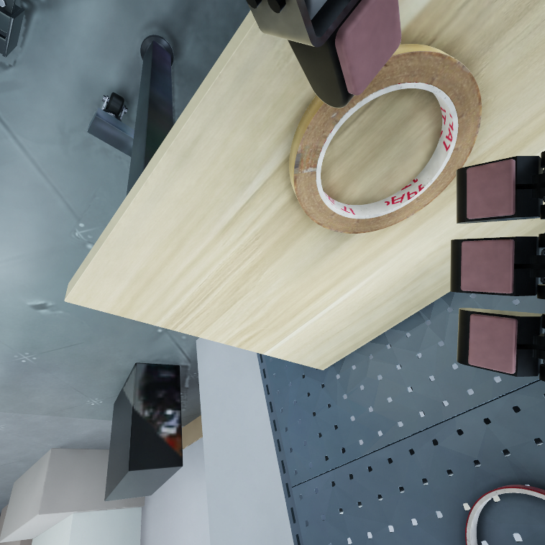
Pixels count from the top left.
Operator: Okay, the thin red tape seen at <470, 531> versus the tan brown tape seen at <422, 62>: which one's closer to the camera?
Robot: tan brown tape
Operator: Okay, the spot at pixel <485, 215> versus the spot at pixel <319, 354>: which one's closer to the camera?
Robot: spot at pixel <485, 215>
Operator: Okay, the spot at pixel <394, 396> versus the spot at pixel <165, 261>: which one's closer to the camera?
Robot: spot at pixel <165, 261>
